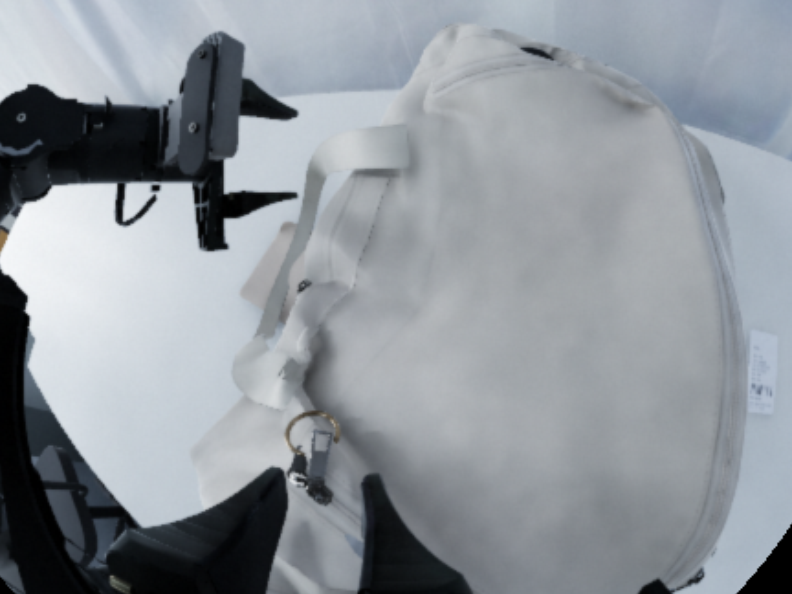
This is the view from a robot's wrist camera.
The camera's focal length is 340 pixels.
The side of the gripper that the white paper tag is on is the right.
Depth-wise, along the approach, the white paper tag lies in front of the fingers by 10 cm.
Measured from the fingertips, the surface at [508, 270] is 15 cm away.
